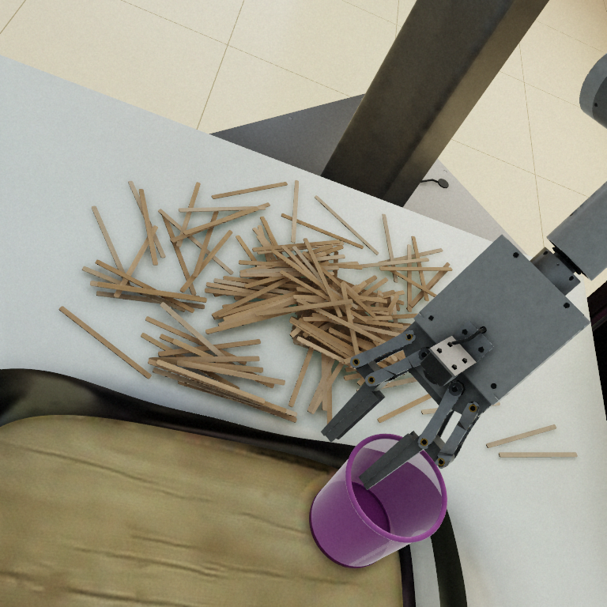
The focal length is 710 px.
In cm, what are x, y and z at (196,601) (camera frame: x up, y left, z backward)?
(-23.6, 8.5, -56.1)

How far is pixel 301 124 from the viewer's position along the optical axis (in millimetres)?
1588

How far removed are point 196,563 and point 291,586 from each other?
83 mm

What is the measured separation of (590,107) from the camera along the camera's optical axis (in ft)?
1.806

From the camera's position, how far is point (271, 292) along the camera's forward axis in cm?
76.5

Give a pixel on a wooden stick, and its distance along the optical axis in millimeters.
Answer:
[172,366], 660 millimeters

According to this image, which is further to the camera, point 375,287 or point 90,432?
point 375,287

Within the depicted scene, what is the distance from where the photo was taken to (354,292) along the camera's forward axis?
79.4 centimetres

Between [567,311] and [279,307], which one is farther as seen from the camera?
[279,307]

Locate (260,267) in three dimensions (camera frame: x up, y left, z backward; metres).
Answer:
(0.039, 0.047, -0.773)

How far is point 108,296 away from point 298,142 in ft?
3.081

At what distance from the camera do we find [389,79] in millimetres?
1207

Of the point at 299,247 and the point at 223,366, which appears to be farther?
the point at 299,247

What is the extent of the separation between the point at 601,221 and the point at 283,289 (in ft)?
1.193

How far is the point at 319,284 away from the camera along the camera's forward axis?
0.775 m

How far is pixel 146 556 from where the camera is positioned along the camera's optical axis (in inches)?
22.31

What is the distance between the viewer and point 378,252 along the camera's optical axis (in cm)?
87.0

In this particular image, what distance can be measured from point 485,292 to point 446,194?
3.761 feet
